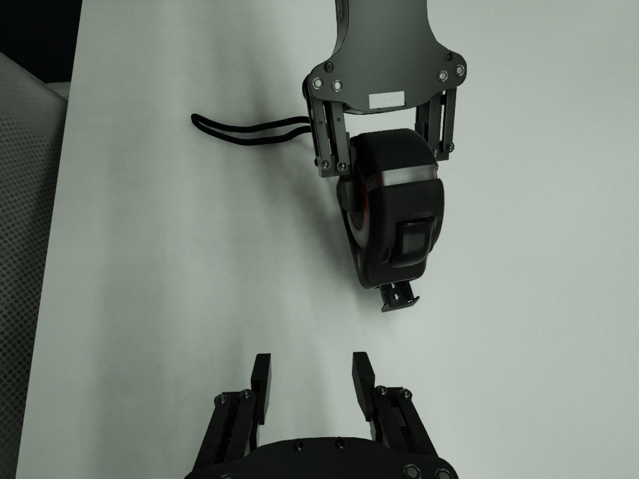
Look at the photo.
From where this photo was taken, how far away is point (550, 340)?
The distance between the lens and point (550, 340) is 249mm.
What's the distance to point (346, 340) from the camera position?
The camera depth at point (346, 340) is 238mm.
ok so point (279, 63) and point (482, 292), which one is further away from the camera in this shot
Of point (279, 63) and point (482, 292), the one sitting further away is point (279, 63).
depth from camera for point (352, 477)
Measured from the camera, point (352, 477) is 107mm away.
Is point (24, 115) more distant from the camera than 100mm?
yes
Where along the depth axis is point (412, 101), counting from the camera?
The camera is separated from point (412, 101) by 183mm.
